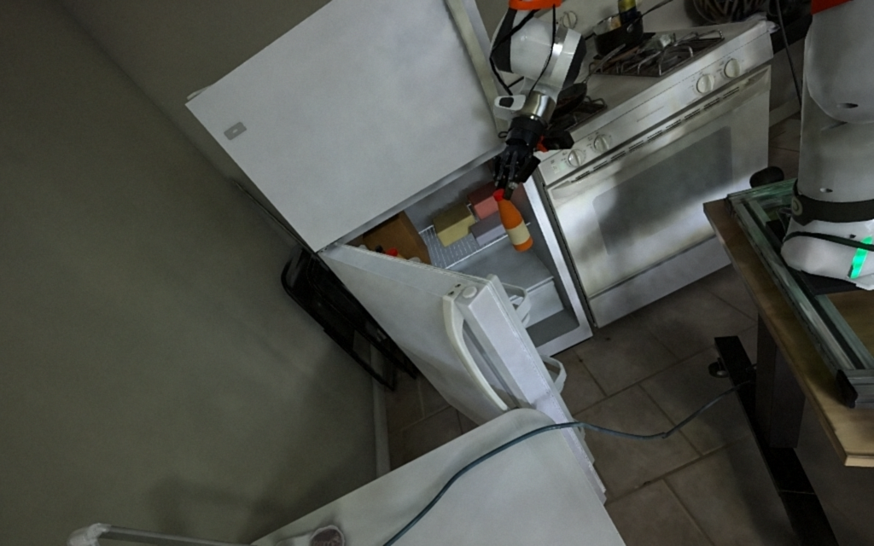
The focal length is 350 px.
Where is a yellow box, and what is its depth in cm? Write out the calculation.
Position in the image: (463, 217)
Edges: (436, 234), (471, 214)
Size in the image = √((471 − 436)² + (234 − 214)²) = 40 px
True size ≈ 17.8 cm
Distance = focal length × true size / size in the image = 350 × 17.8 / 40 = 155.8 cm
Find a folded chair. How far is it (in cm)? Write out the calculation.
Position in the image: (340, 327)
Edges: (288, 258), (380, 383)
Size in the image = √((380 − 288)² + (383 − 258)²) = 155 px
True size ≈ 83.4 cm
Distance = focal length × true size / size in the image = 350 × 83.4 / 155 = 188.3 cm
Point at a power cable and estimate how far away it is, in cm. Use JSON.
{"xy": [566, 425], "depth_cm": 63.7}
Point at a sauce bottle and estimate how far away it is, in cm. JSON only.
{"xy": [516, 238], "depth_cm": 83.4}
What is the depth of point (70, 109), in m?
1.07
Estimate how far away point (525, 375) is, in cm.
68.0
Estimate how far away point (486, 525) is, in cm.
58.2
